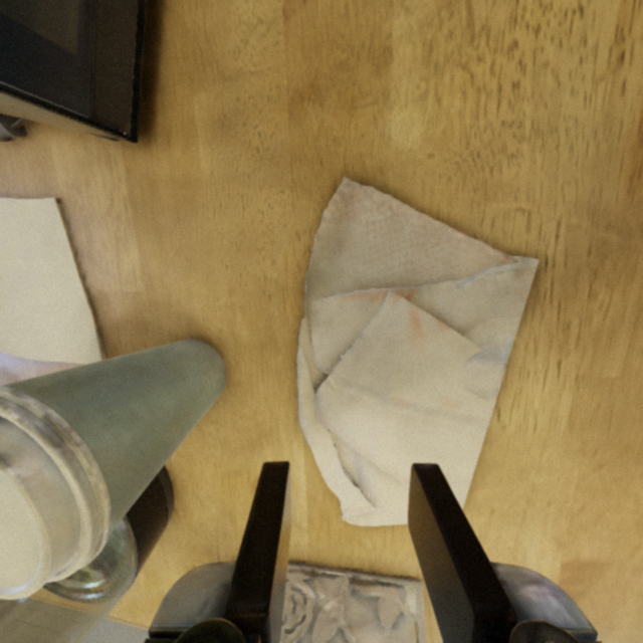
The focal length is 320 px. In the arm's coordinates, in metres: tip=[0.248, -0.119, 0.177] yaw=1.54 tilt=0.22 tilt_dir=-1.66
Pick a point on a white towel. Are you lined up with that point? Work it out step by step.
White towel: at (393, 339)
Going straight down, the gripper lands at: (375, 347)
Gap right in the picture ~ 0.011 m
Gap up in the picture ~ 0.007 m
Picture right, in the arm's axes = (cos(yaw), sin(yaw)) = (cos(1.54), sin(1.54)) = (0.031, 1.000)
Picture up, in the arm's axes = (-sin(yaw), cos(yaw)) = (-1.000, 0.031)
Move = gap right * picture right + gap up * picture up = 0.011 * (0.031, 1.000) + 0.007 * (-1.000, 0.031) = (-0.007, 0.011) m
Goal = tip + move = (0.248, -0.119) + (-0.007, 0.011) = (0.241, -0.108) m
Distance to move = sqrt((-0.007)**2 + 0.011**2) = 0.013 m
Lined up (within 0.02 m)? 0.013 < 0.02, so yes
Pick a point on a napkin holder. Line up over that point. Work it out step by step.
Napkin holder: at (333, 611)
Going straight down, the gripper lands at: (375, 347)
Gap right in the picture ~ -0.023 m
Gap up in the picture ~ -0.208 m
Picture right, in the arm's axes = (cos(yaw), sin(yaw)) = (cos(1.54), sin(1.54)) = (0.031, 1.000)
Picture up, in the arm's axes = (-sin(yaw), cos(yaw)) = (-1.000, 0.031)
Move = gap right * picture right + gap up * picture up = -0.023 * (0.031, 1.000) + (-0.208) * (-1.000, 0.031) = (0.207, -0.029) m
Goal = tip + move = (0.248, -0.119) + (0.207, -0.029) = (0.455, -0.148) m
Distance to move = sqrt(0.207**2 + (-0.029)**2) = 0.209 m
Lined up to begin with (within 0.02 m)? 0.209 >= 0.02, so no
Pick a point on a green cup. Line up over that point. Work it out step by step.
Green cup: at (139, 402)
Going straight down, the gripper lands at: (375, 347)
Gap right in the picture ~ -0.115 m
Gap up in the picture ~ -0.012 m
Picture right, in the arm's axes = (cos(yaw), sin(yaw)) = (cos(1.54), sin(1.54)) = (0.031, 1.000)
Picture up, in the arm's axes = (-sin(yaw), cos(yaw)) = (-1.000, 0.031)
Move = gap right * picture right + gap up * picture up = -0.115 * (0.031, 1.000) + (-0.012) * (-1.000, 0.031) = (0.008, -0.115) m
Goal = tip + move = (0.248, -0.119) + (0.008, -0.115) = (0.256, -0.234) m
Distance to move = sqrt(0.008**2 + (-0.115)**2) = 0.115 m
Lined up to begin with (within 0.02 m)? 0.115 >= 0.02, so no
